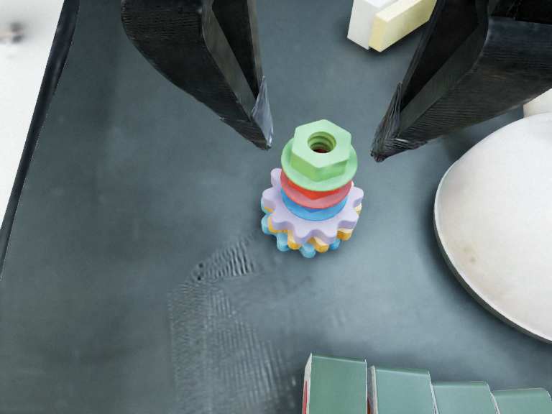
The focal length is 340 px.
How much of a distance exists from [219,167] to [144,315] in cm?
10.1

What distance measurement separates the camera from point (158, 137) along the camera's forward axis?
0.241 metres

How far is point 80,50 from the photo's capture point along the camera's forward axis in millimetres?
292

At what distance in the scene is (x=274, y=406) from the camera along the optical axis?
0.510ft

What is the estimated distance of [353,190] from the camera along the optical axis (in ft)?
0.592

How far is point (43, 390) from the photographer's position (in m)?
0.160

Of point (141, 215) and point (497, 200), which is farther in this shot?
point (141, 215)

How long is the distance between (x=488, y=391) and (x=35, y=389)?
0.193m

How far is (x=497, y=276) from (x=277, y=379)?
0.112 meters

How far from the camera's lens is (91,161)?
231mm

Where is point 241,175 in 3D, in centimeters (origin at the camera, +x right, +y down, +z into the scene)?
(-2.2, -2.1, 22.4)

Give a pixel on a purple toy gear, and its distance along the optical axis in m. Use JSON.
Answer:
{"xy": [302, 226], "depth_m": 0.170}

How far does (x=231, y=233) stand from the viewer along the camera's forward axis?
20.2cm

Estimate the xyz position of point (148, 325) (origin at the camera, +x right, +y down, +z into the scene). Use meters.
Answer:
(-0.065, 0.060, 0.175)

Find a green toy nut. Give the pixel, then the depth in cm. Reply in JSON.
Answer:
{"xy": [306, 163], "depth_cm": 14.2}

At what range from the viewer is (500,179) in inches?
6.13

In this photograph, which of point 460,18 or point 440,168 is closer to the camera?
point 460,18

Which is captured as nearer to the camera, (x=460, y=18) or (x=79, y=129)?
(x=460, y=18)

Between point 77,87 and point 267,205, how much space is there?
0.196 m
